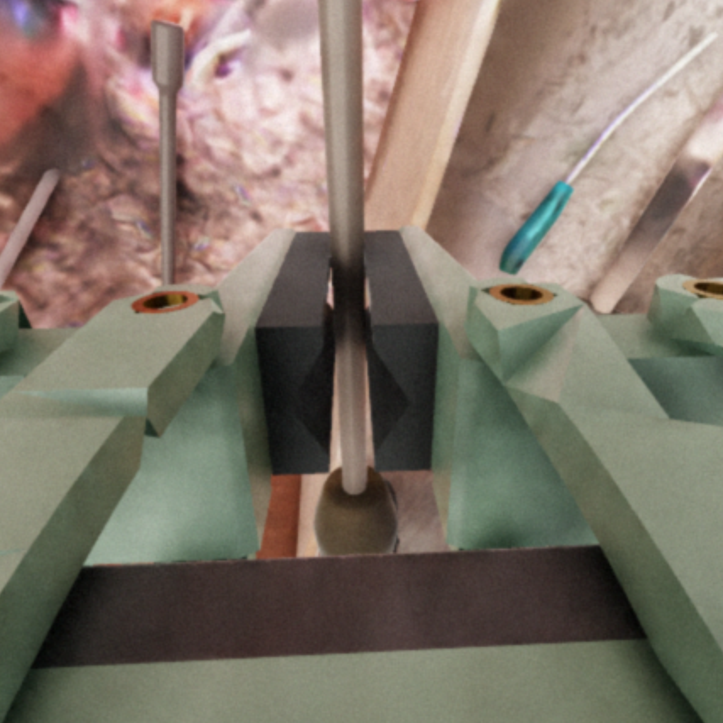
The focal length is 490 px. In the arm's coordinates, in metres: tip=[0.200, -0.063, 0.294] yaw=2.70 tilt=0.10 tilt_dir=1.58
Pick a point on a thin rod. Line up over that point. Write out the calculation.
Thin rod: pixel (39, 195)
Spot straight below the gripper: (330, 128)
Offset right in the image ≈ -0.187 m
Offset up in the image ≈ -0.035 m
Image right, in the arm's axes = (cos(yaw), sin(yaw)) = (cos(2.70), sin(2.70)) = (-0.904, 0.427)
Image up, in the arm's axes = (-sin(yaw), cos(yaw)) = (-0.427, -0.904)
Move = offset right * image right + offset up * image up = -0.187 * (-0.904, 0.427) + (-0.035) * (-0.427, -0.904) = (0.184, -0.048) m
Goal = tip + move = (0.200, -0.063) + (0.184, -0.048) = (0.384, -0.111) m
Distance to move = sqrt(0.184^2 + (-0.048)^2) = 0.190 m
Lined up before the move (within 0.02 m)? 0.190 >= 0.02, so no
